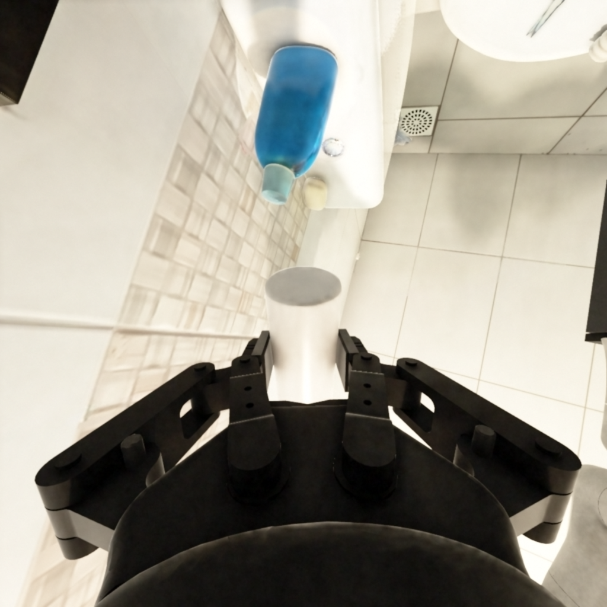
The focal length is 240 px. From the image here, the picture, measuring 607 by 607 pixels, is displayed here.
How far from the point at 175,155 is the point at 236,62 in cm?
14.4

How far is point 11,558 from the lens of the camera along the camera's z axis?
0.18m

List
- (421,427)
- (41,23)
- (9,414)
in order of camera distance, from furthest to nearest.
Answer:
(9,414), (41,23), (421,427)

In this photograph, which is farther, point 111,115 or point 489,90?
point 489,90

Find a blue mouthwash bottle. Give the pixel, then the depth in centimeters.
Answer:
[281,117], 23.9 centimeters

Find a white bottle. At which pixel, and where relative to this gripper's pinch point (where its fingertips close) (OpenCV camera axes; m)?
[296,356], offset (-0.004, 0.000, -0.024)

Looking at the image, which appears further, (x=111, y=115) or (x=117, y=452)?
(x=111, y=115)

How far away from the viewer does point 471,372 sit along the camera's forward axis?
1042 mm

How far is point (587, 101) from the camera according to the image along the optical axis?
86.4 centimetres

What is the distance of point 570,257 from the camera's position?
100.4 centimetres

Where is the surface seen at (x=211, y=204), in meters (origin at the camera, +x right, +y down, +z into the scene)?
(-0.107, -0.115, 0.282)

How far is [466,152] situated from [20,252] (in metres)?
1.60

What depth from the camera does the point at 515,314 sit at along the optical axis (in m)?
1.03

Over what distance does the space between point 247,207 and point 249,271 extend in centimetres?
9.5

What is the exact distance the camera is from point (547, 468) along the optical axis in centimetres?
5.8

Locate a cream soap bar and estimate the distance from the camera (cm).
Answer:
(315, 200), 48.4 cm

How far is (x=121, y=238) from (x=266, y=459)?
0.22 metres

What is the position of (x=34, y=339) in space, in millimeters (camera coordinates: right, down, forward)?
(-182, 25, 164)

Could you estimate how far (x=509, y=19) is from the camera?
424 millimetres

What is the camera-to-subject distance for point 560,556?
495 millimetres

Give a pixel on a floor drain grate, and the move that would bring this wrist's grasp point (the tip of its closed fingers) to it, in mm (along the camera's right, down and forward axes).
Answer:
(414, 124), offset (511, -854, 968)
